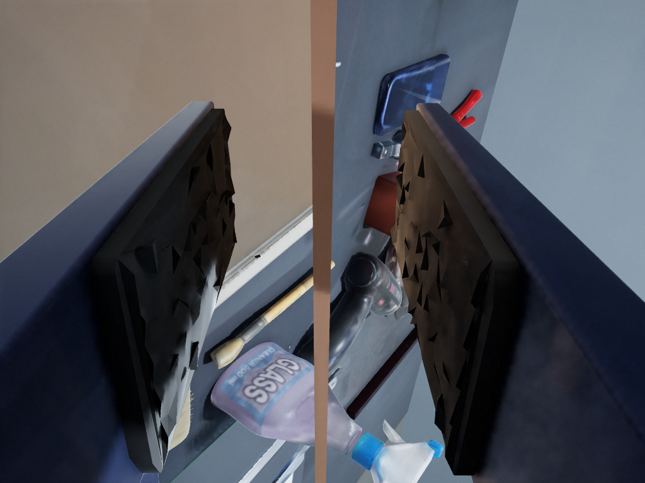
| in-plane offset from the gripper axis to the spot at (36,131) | 138mm left, 38mm down |
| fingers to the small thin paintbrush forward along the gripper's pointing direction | 276mm |
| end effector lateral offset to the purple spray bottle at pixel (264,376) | 57mm left |
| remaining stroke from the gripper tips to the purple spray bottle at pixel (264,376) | 297mm |
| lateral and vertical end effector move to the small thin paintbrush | 89mm left, 283mm down |
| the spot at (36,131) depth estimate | 248mm |
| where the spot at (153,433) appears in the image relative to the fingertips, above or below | below |
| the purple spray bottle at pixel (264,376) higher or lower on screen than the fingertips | lower |
